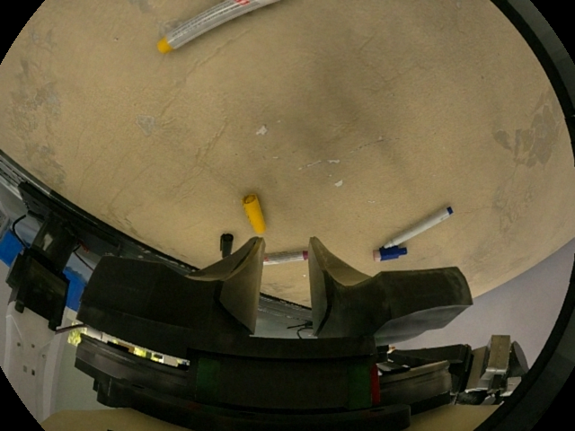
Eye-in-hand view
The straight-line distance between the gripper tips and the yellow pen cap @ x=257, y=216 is 2 inches.
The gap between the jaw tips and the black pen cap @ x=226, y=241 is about 4 inches.
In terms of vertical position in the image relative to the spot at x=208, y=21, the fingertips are further down.
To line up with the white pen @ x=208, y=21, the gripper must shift left.
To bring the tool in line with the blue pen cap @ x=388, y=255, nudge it right.
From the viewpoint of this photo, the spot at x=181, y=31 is 3 inches away.
